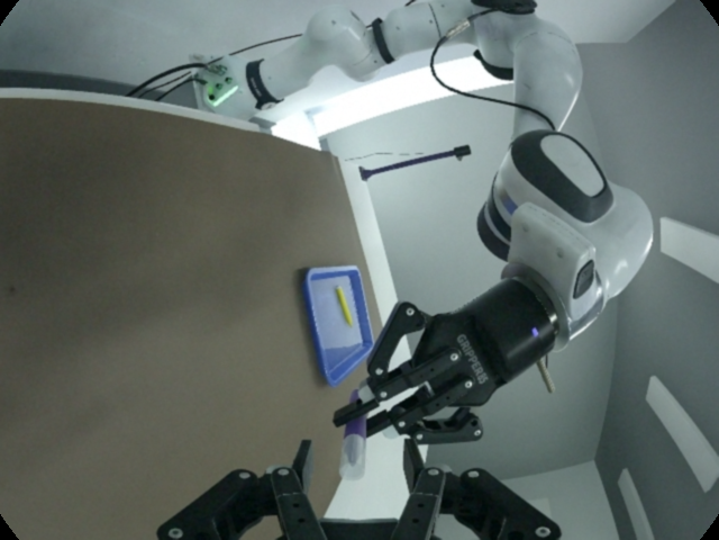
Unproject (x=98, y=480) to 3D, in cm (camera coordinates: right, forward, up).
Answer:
(-25.8, 16.0, -20.8)

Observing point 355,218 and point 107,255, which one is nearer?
point 107,255

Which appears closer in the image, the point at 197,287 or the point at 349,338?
the point at 197,287

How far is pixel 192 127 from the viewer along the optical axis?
0.390m

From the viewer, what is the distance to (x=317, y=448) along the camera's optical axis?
0.540 meters

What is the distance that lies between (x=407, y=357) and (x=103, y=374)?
1.350 m

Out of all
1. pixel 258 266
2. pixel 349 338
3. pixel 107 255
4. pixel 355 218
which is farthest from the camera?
pixel 355 218

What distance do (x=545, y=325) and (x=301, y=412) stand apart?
483 mm

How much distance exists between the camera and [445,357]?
0.200 metres

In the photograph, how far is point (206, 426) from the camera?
1.049 ft

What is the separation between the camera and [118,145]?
0.861 feet

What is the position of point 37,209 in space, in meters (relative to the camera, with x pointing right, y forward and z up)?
(-0.313, 0.164, 0.058)

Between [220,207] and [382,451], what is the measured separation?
88.9cm

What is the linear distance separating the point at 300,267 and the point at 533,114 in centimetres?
53.0

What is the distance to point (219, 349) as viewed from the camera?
0.383 m

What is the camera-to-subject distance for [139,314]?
0.901 ft

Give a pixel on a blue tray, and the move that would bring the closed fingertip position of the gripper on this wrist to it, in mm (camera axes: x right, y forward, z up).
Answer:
(344, 344), offset (-39, 609, -87)

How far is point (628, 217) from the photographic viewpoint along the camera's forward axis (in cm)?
18.9
